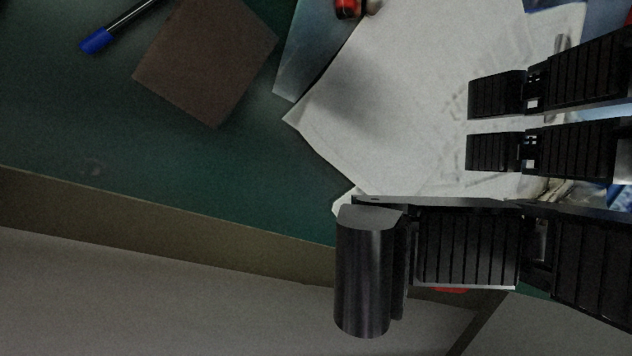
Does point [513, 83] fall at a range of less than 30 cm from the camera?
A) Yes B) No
A
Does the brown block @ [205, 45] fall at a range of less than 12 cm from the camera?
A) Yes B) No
B
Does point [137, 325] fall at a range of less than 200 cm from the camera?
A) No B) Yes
B
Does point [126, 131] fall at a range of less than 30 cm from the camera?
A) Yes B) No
A
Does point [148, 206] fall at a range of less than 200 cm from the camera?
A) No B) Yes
B
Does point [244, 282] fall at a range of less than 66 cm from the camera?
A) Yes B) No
B
